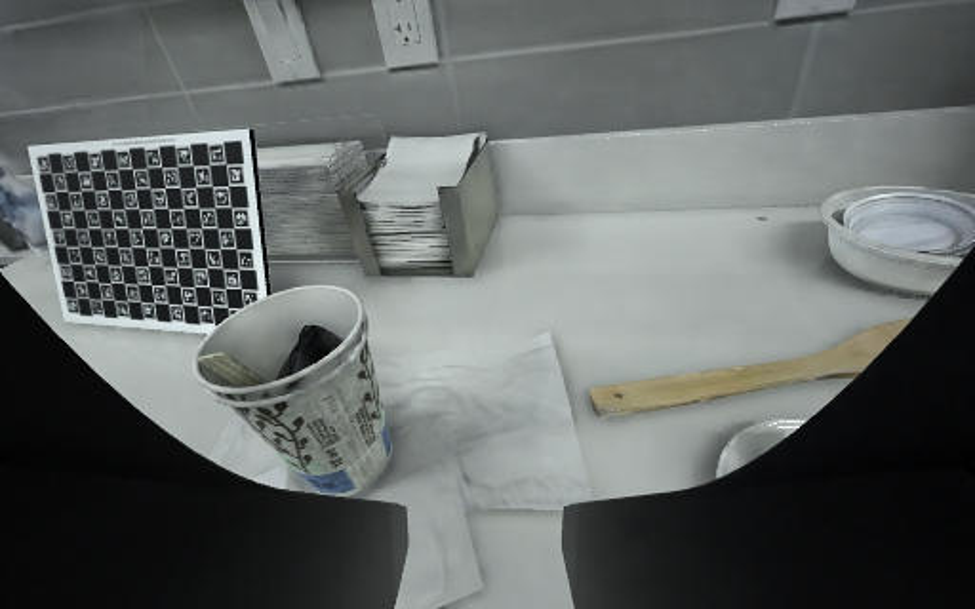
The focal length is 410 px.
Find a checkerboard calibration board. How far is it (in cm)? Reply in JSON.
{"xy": [181, 267], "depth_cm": 43.9}
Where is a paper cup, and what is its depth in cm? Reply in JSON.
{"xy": [345, 438], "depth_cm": 24.0}
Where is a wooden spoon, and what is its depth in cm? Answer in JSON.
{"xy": [665, 394], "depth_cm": 30.3}
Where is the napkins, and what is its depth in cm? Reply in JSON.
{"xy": [391, 255], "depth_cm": 49.5}
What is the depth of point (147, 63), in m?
0.59
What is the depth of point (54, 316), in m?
0.53
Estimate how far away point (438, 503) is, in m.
0.26
